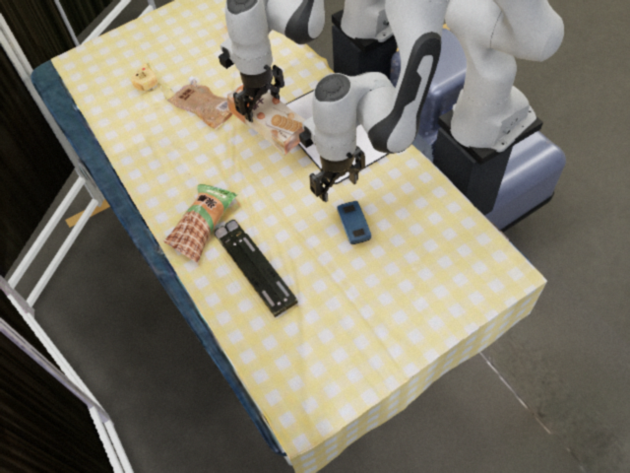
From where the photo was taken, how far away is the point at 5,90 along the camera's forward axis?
1.88 m

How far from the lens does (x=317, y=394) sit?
1.31m

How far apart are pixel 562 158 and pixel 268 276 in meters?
1.14

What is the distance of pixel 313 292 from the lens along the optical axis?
1.44 meters

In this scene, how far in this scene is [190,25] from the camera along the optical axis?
1.94 meters

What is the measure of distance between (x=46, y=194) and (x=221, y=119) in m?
0.83

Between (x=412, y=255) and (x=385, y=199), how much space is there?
170mm

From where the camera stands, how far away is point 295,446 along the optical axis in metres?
1.26

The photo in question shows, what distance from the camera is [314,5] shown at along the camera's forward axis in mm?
1349

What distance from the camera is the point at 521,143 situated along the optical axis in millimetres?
2082

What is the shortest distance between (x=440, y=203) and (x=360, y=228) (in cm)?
21.3

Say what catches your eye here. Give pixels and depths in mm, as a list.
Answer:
- brown packet (211, 105): 1741 mm
- orange tape measure (146, 82): 1778 mm
- black folded stand (245, 253): 1484 mm
- blue eraser (349, 217): 1514 mm

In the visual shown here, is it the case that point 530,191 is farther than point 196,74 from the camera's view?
Yes

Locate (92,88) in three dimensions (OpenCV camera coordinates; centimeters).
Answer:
(-63.8, -42.4, 182.4)

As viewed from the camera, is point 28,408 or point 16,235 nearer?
point 28,408

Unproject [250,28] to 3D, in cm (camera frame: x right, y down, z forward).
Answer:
(-13.6, -43.9, 134.5)

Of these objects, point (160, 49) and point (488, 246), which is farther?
point (160, 49)

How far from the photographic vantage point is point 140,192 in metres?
1.62
